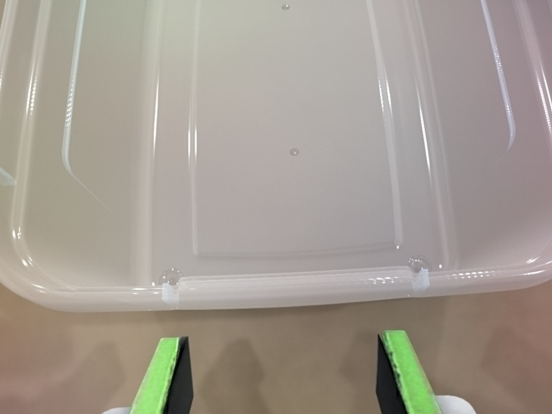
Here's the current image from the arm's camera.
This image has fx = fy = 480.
Query: Looking at this frame, how far are the fingertips from point (459, 342), in meters? Digits only.
Result: 0.123
